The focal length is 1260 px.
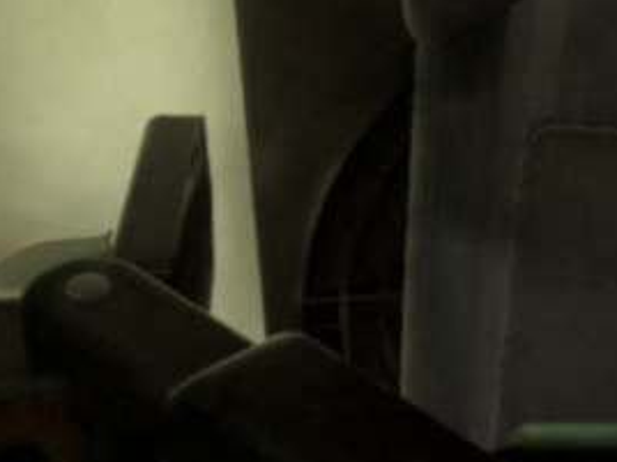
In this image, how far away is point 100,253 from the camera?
0.125 metres

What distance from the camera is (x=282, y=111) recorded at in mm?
188

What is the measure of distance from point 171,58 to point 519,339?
0.074 meters

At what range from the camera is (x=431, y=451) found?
3.28 inches

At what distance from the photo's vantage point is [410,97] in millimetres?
197

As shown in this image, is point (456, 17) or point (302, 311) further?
point (302, 311)

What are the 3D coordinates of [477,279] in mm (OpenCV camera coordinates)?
(21, 6, 156)

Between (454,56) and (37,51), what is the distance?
0.078 m

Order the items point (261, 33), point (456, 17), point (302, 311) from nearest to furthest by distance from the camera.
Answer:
point (456, 17), point (261, 33), point (302, 311)

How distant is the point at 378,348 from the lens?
219 mm

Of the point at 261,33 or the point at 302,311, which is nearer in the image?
the point at 261,33

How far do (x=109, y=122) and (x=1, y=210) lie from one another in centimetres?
2.5

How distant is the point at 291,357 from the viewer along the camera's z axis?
92 millimetres

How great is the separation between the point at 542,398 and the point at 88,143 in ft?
0.283

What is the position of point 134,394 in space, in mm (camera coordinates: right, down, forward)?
(-13, 13, 97)

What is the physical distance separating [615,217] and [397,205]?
61 mm

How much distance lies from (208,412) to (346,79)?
104mm

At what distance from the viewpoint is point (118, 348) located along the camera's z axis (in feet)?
0.331

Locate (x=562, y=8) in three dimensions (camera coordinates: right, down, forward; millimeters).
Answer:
(27, -24, 134)

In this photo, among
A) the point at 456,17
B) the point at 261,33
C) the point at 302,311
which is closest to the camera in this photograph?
the point at 456,17

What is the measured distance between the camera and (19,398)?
10.6 cm

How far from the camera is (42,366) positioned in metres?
0.109
